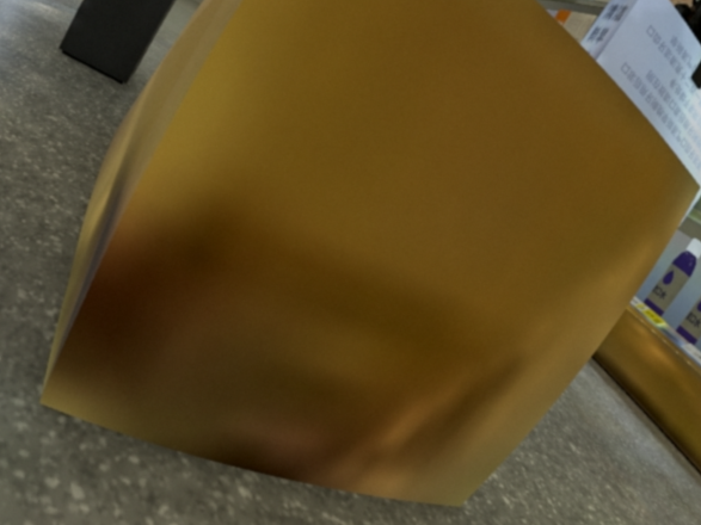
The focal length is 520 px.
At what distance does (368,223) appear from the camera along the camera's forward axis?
215mm

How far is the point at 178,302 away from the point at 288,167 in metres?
0.073

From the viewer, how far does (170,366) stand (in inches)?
8.70

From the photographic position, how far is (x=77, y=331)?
0.658ft

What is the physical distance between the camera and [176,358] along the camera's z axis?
0.220 metres

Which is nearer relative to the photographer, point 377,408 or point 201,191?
point 201,191

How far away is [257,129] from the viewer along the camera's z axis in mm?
184

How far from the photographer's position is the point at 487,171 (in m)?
0.220

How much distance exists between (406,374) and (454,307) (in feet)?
0.141

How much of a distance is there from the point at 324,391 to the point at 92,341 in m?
0.112

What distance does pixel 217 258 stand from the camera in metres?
0.203

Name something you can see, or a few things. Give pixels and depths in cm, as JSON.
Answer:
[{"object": "brown cardboard box", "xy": [306, 150], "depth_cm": 19.3}]

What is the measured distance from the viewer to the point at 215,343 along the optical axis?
0.726 feet

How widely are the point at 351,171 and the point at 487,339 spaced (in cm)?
12.3

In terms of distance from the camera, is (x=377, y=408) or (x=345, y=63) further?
(x=377, y=408)

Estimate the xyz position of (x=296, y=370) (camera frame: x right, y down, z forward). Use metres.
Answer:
(-0.025, 0.051, 0.240)

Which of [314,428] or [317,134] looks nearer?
[317,134]

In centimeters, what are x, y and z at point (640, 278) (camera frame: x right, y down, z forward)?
(18.1, 1.3, 29.0)
